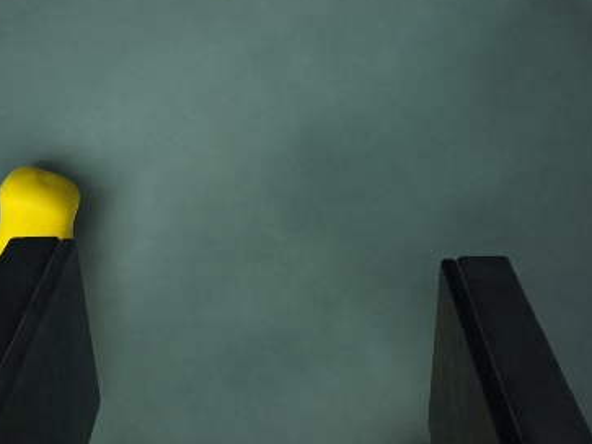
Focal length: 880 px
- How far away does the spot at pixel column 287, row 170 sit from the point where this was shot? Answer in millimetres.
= 154
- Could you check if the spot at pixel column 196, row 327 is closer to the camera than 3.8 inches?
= nope
